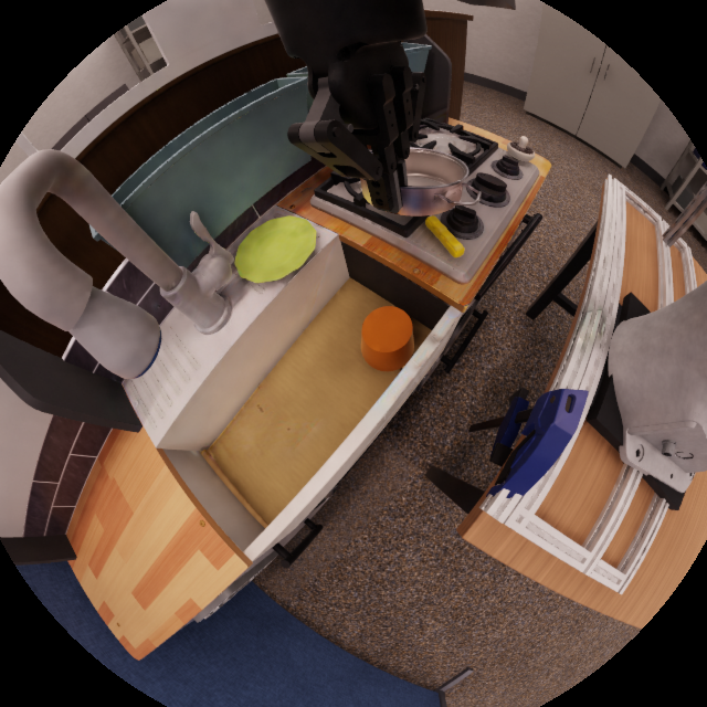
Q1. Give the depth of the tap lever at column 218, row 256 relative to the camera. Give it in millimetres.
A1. Roughly 234 millimetres.

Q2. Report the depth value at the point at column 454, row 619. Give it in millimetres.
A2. Roughly 503 millimetres.

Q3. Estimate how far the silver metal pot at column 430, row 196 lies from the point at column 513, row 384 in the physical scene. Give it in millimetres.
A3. Roughly 709 millimetres.

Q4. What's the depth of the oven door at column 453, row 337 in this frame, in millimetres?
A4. Roughly 597 millimetres.

